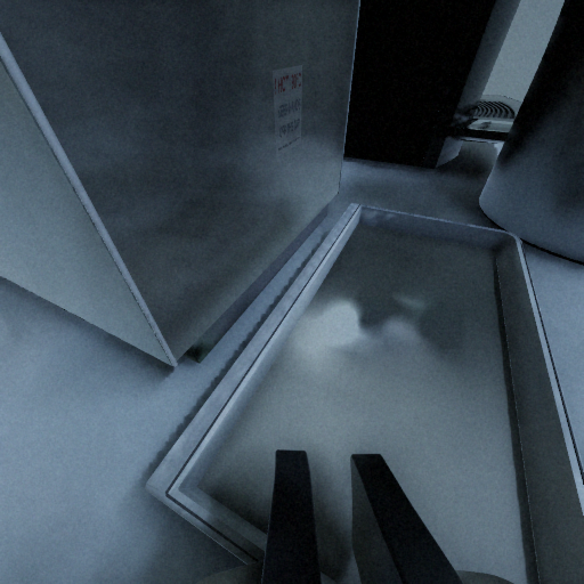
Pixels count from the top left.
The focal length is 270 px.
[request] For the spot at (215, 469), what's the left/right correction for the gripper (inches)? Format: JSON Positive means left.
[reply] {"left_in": 1.2}
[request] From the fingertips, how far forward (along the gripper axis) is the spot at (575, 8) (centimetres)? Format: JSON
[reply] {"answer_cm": 7.3}
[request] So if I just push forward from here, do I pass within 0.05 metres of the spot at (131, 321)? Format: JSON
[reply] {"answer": false}
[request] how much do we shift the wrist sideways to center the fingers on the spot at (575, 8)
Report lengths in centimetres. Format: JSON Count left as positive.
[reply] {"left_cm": -14.2}
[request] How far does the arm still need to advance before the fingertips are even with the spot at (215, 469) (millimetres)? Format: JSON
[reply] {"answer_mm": 16}
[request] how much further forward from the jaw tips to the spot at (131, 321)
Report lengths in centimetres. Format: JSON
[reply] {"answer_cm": 2.1}
